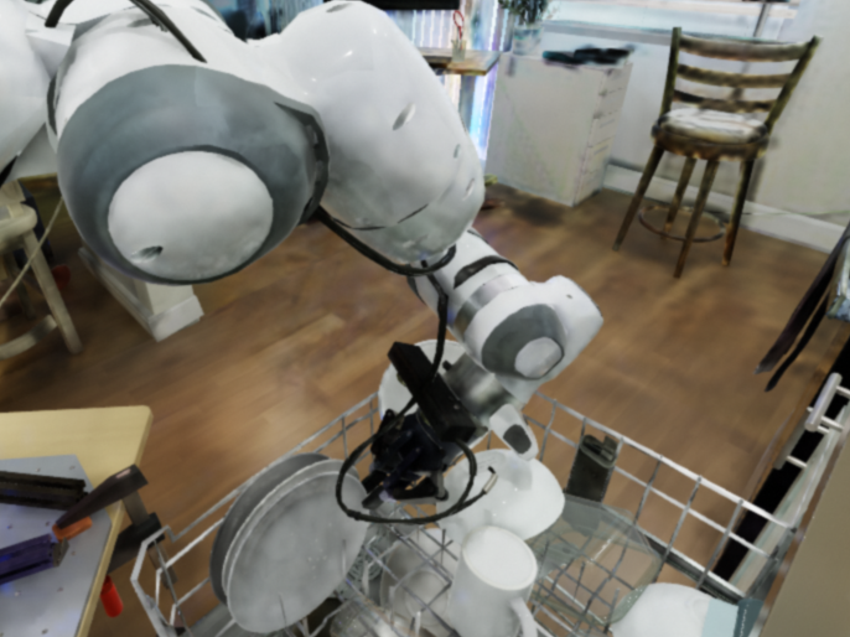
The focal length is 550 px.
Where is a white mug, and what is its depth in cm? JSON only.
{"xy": [485, 591], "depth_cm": 57.3}
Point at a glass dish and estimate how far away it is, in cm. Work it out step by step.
Position in the image: (582, 564)
Opposite edges: (552, 607), (626, 509)
Apparent size = sqrt((626 - 552)^2 + (607 - 509)^2) = 123 px
Physical size ≈ 14.0 cm
Depth = focal length * physical size / apparent size = 550 * 14.0 / 123 = 62.6 cm
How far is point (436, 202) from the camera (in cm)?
34.1
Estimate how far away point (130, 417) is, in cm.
75.9
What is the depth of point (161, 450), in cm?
161.3
